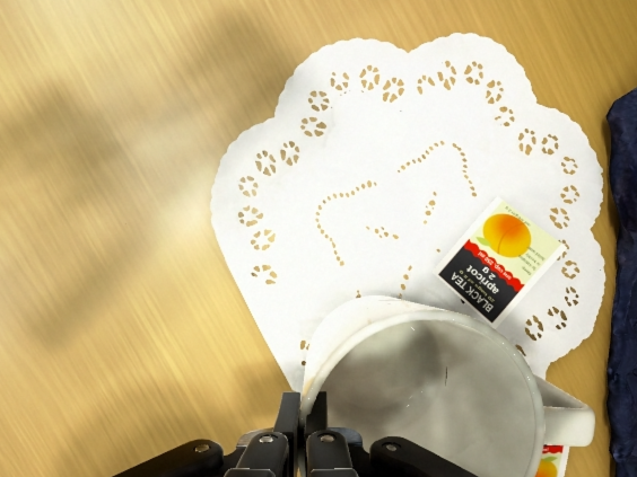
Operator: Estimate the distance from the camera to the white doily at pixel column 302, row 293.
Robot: 25.1 cm
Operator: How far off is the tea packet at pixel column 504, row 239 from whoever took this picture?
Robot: 25.7 cm
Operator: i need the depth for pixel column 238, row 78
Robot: 24.4 cm
